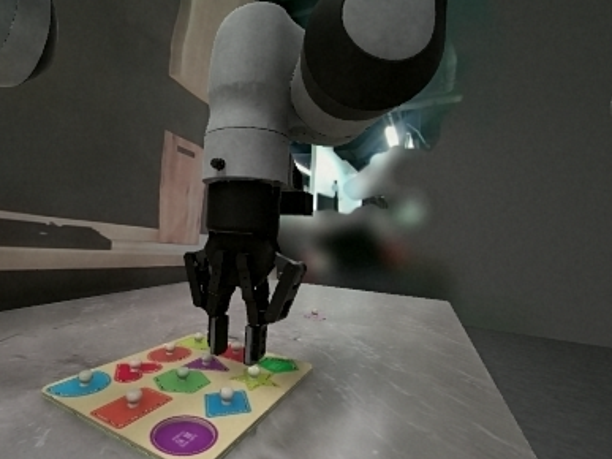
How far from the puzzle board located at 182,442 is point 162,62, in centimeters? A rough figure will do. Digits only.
90

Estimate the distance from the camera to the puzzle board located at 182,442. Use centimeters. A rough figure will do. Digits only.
23

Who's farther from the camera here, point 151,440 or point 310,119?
point 310,119

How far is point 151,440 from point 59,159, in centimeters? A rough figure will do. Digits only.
58

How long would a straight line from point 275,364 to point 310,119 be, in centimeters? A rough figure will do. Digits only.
28

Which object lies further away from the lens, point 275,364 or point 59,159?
point 59,159

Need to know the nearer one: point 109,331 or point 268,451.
point 268,451

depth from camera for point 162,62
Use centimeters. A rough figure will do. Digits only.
82

